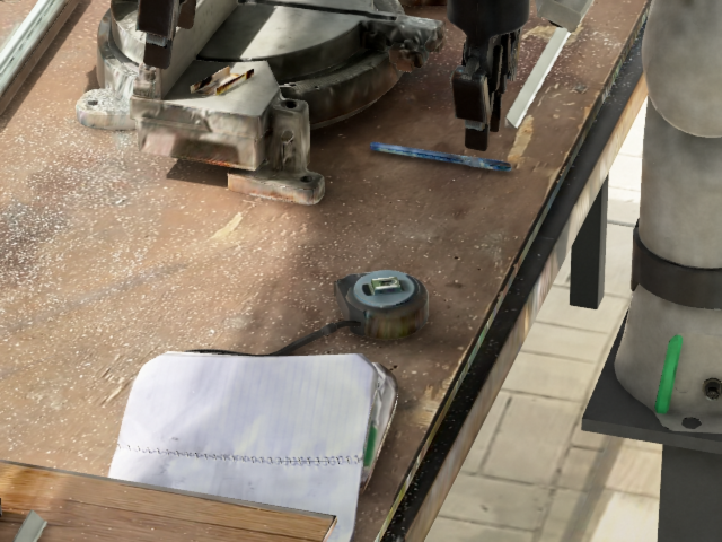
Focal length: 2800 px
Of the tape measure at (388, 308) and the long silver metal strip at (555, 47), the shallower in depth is the tape measure.
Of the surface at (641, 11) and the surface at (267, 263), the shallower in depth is the surface at (267, 263).
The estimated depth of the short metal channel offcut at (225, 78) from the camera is two hundred sixty-one centimetres.
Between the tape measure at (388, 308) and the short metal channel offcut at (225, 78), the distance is thirty-five centimetres.
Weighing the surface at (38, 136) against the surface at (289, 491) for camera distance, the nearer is the surface at (289, 491).
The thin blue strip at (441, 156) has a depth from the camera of two hundred sixty-four centimetres.
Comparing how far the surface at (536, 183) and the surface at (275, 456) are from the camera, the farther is the surface at (536, 183).
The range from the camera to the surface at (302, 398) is two hundred twenty-nine centimetres.
